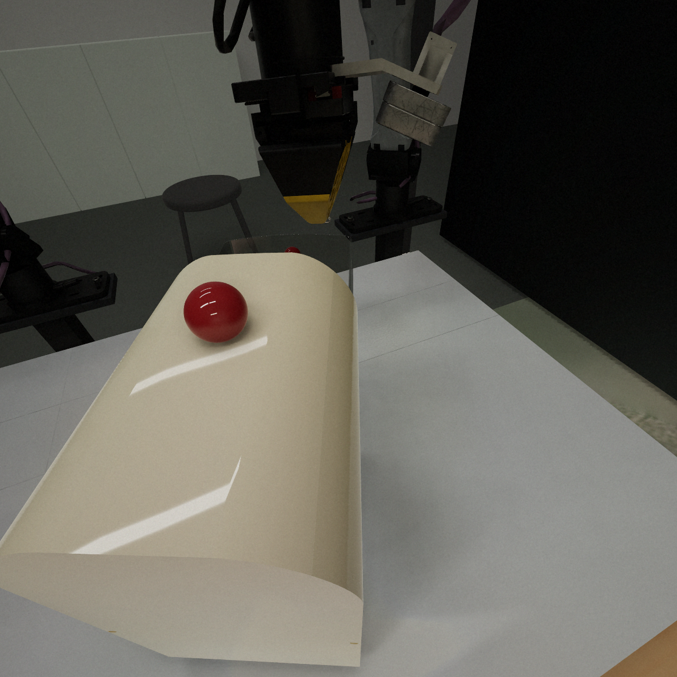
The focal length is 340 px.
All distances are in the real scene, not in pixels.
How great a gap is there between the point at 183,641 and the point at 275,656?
0.186 feet

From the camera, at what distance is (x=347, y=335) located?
0.177m

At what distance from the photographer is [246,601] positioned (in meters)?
0.114

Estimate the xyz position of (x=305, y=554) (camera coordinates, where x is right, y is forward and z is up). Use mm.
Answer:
(-9, 94, -59)

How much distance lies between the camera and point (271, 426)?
114 millimetres

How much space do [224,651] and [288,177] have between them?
298 mm

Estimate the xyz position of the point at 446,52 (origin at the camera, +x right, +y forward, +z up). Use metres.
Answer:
(0.070, 0.225, 0.188)

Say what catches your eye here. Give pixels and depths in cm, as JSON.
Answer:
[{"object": "cream dome topped box", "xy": [161, 539], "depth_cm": 8.9}]

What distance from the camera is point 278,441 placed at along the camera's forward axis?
112 millimetres

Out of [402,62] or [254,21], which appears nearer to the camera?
[254,21]

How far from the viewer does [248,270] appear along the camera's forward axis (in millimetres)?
184

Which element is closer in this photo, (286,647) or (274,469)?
(274,469)

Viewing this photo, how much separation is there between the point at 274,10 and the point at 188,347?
0.667ft

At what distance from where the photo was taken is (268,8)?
0.646 feet

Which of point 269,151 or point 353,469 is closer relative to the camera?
point 353,469

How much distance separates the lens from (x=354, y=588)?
0.104 m

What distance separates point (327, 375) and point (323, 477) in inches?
1.72

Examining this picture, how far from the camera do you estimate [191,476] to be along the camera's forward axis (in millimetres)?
101
